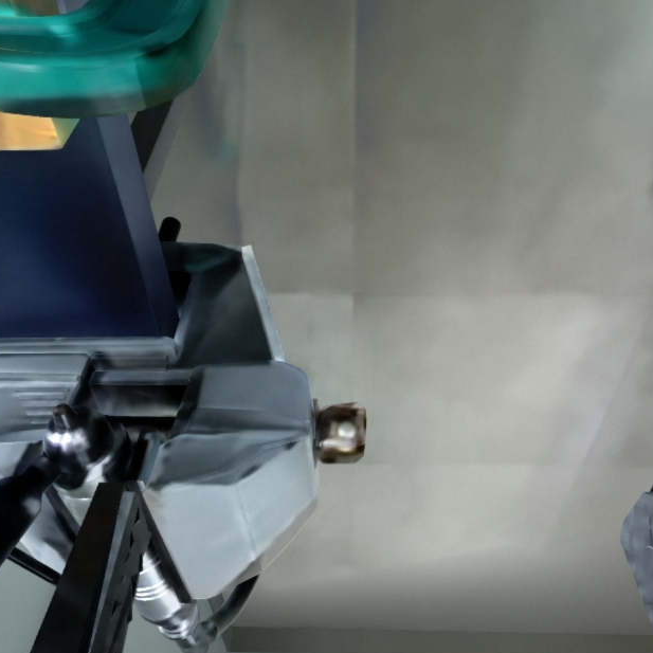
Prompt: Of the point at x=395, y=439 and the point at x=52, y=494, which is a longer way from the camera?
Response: The point at x=395, y=439.

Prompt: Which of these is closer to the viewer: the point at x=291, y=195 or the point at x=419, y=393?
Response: The point at x=291, y=195.

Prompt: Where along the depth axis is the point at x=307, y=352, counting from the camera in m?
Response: 1.458 m.

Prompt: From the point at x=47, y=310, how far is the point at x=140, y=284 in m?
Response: 0.040 m.

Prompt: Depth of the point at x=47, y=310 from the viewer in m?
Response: 0.245 m.

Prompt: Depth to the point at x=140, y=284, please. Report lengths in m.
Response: 0.235 m.

